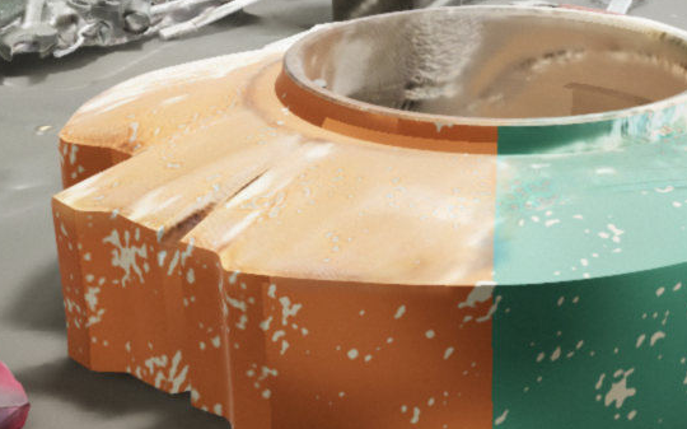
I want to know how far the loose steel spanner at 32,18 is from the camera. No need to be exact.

2.4 m, roughly.

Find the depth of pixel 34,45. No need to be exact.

Roughly 2.4 m from the viewpoint.

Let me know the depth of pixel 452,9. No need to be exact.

I'd estimate 1.9 m.

